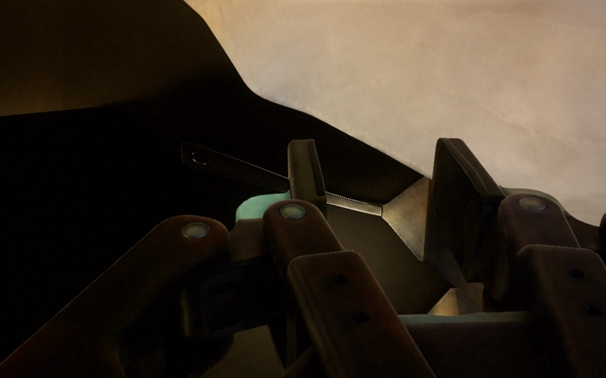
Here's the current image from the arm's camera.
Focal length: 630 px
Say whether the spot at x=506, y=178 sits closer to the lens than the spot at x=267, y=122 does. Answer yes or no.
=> yes
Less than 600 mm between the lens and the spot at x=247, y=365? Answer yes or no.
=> yes
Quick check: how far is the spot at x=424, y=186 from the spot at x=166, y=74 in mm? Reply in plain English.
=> About 192 mm.
